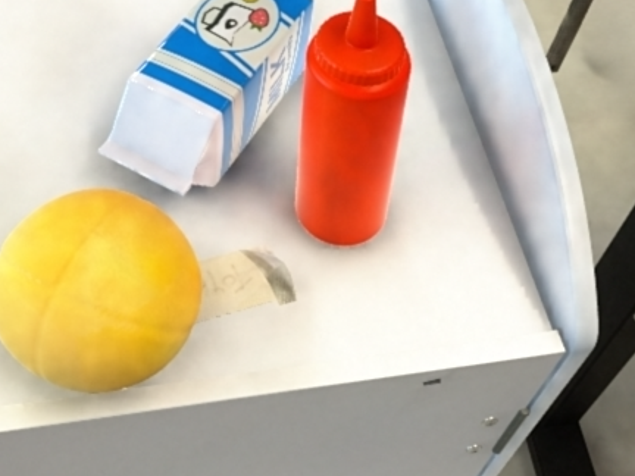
Depth estimate for the spot at (568, 345), please. Reply in plain English. Answer: It's 0.350 meters away.
How far is the red squeeze bottle near (344, 93) from where the picture was taken? Reply in plain English. Answer: About 0.297 meters from the camera.
Camera distance of the yellow ball near (131, 288)? Reply in plain English. Answer: 0.279 meters from the camera.
What distance separates the spot at (131, 440) from the camera? Reply in plain English. Answer: Close to 0.336 meters.
What distance separates the spot at (343, 62) from the camera? Reply in plain English. Answer: Maybe 0.293 meters.
